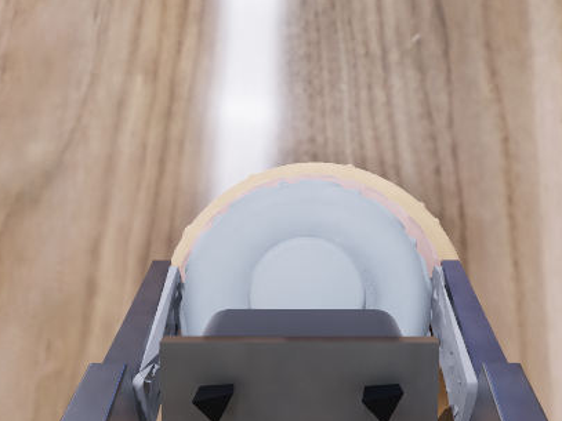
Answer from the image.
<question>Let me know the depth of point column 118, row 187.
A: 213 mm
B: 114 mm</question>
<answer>A: 213 mm</answer>
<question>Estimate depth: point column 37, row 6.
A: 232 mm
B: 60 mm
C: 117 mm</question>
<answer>A: 232 mm</answer>
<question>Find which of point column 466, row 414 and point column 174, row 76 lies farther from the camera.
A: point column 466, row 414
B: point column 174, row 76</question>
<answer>B: point column 174, row 76</answer>
